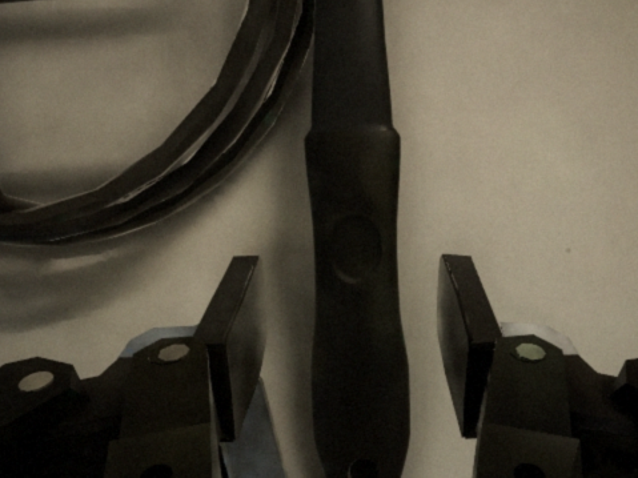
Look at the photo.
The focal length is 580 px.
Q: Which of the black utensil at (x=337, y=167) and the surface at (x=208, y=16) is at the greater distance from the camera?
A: the surface at (x=208, y=16)
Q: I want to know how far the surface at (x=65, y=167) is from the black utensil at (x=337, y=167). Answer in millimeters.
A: approx. 90 millimetres
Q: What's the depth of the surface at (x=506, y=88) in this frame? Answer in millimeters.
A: approx. 169 millimetres
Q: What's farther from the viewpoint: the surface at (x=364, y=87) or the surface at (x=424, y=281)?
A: the surface at (x=424, y=281)
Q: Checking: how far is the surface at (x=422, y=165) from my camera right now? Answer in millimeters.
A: approx. 174 millimetres
